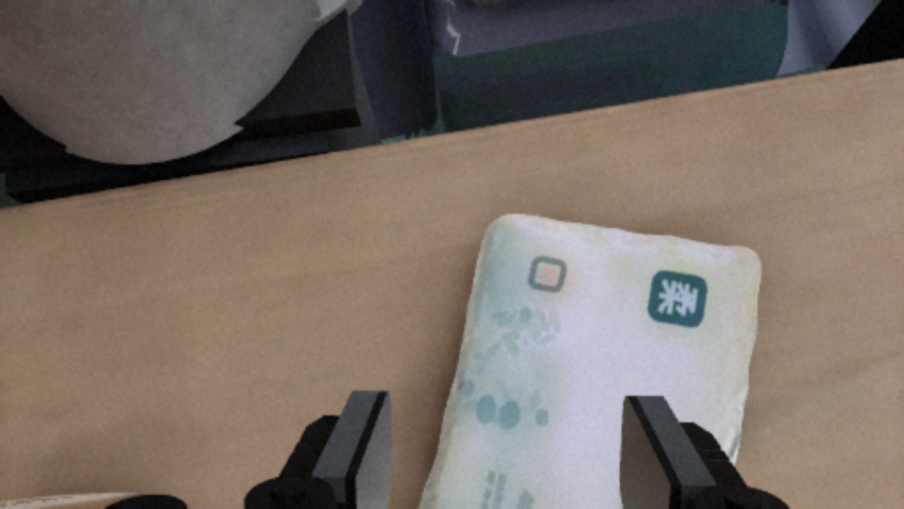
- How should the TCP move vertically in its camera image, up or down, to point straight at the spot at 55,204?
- up
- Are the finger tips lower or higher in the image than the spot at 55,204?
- lower
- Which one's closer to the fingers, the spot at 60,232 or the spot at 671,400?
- the spot at 671,400
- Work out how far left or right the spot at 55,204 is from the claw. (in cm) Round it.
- left by 19 centimeters
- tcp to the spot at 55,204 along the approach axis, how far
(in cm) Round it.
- 19 centimeters
